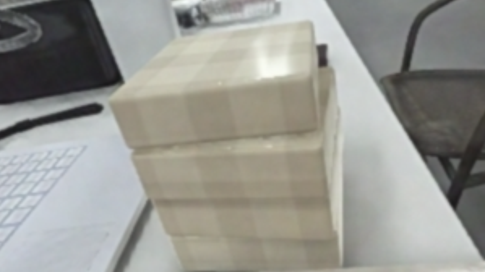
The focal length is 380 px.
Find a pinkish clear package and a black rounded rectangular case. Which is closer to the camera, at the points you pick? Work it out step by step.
Pinkish clear package: at (214, 10), depth ≈ 81.0 cm
Black rounded rectangular case: at (34, 44), depth ≈ 52.2 cm
Compare the depths: 52.2 < 81.0
Closer to the camera: black rounded rectangular case
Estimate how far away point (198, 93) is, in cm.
17.5
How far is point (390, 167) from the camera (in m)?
0.29
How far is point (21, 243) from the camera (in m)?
0.26
